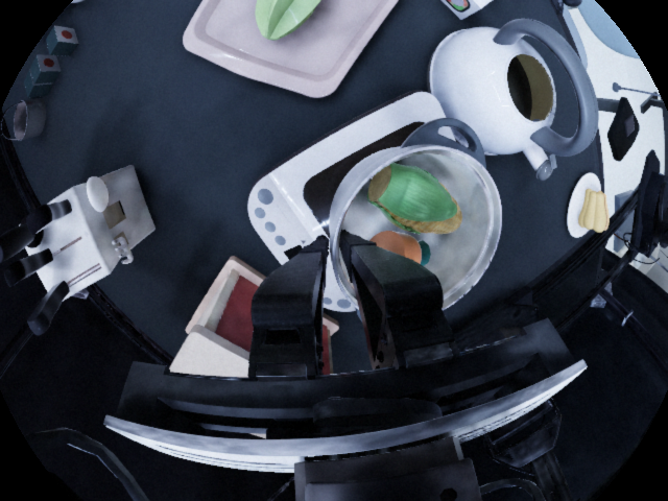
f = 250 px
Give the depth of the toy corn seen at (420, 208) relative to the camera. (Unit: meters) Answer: around 0.137m
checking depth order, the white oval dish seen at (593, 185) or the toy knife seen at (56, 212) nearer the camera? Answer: the toy knife
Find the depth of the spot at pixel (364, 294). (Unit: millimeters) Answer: around 117mm
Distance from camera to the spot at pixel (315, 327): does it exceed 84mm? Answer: yes
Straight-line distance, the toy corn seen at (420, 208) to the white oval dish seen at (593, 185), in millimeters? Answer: around 341mm
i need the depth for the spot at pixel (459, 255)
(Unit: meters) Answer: around 0.179m
